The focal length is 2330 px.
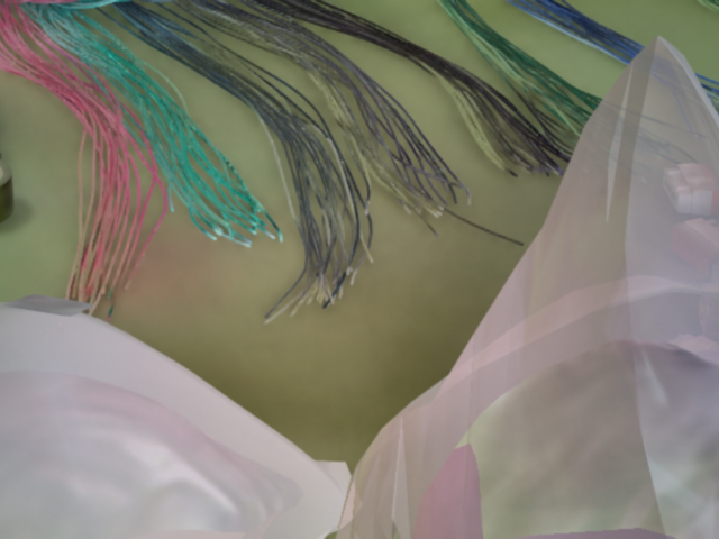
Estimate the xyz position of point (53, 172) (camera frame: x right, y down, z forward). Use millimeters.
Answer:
(-147, -47, 1119)

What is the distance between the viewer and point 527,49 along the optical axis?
125.9 centimetres

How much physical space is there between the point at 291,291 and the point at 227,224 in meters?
0.07

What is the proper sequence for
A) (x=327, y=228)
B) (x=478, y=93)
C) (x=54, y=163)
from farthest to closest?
1. (x=478, y=93)
2. (x=54, y=163)
3. (x=327, y=228)

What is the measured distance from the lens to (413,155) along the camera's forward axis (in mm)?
1136

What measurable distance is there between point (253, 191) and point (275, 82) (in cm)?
13.4

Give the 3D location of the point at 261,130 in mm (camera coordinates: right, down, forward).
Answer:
(-49, -69, 1163)

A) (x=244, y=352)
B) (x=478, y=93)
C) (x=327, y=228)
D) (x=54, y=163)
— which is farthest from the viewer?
(x=478, y=93)

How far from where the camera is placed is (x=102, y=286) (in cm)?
100.4

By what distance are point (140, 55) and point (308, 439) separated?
0.41 meters

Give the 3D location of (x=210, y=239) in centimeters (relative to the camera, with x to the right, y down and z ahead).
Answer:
(-6.7, -1.3, 105.4)

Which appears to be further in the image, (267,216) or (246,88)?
(246,88)

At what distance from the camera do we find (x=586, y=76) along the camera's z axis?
1.23 m

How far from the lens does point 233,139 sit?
1.15 meters

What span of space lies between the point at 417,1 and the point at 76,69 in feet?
0.69

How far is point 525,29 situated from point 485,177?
0.20 meters

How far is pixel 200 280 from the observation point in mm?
1019

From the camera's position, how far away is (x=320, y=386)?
93.6 cm

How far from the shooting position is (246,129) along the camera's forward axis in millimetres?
1164

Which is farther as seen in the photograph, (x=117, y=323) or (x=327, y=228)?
(x=327, y=228)

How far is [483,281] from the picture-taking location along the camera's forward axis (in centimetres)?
101.8

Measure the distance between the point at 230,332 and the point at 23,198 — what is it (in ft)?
0.55

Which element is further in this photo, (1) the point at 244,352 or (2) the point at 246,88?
(2) the point at 246,88
